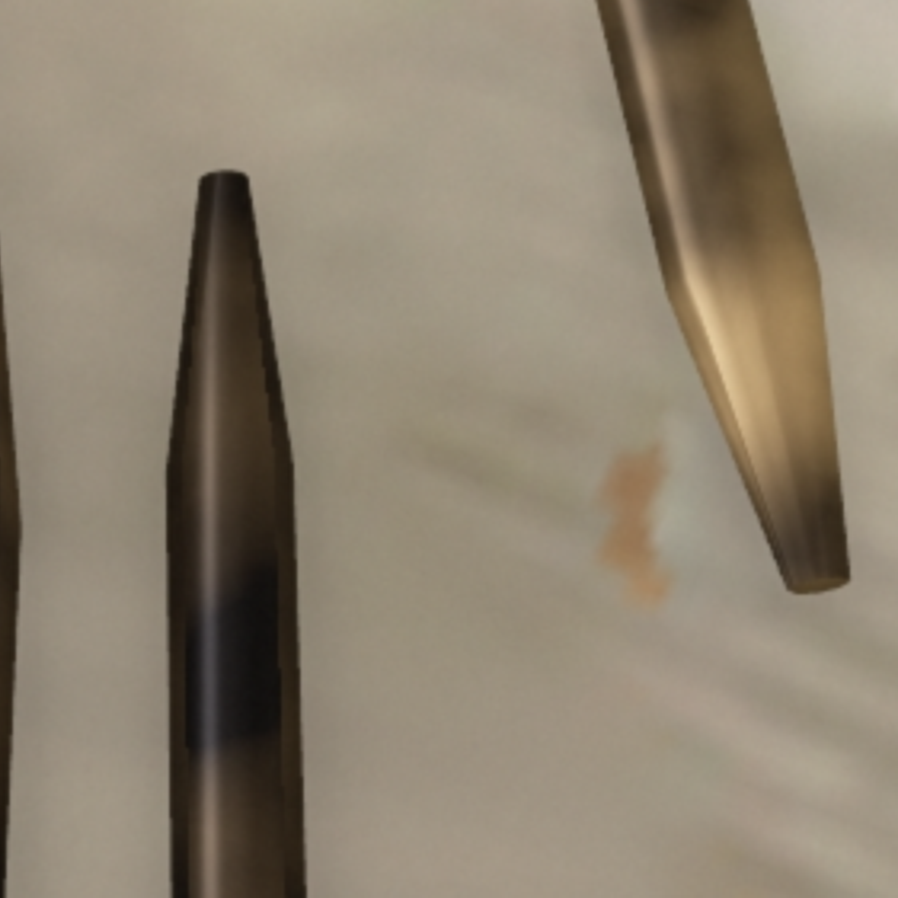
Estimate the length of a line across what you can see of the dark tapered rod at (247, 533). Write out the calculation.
True size ≈ 1.0 cm
Opposite edges: (166, 534), (296, 533)
Size in the image = √((296 - 166)² + (534 - 533)²) = 130 px
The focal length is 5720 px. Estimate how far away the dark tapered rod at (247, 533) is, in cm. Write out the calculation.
Distance = focal length × true size / size in the image = 5720 × 1.0 / 130 = 44.0 cm
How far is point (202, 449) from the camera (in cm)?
44.4
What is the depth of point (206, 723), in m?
0.43
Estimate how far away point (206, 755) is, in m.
0.43
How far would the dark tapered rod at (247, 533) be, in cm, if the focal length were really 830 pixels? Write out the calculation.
Distance = focal length × true size / size in the image = 830 × 1.0 / 130 = 6.4 cm
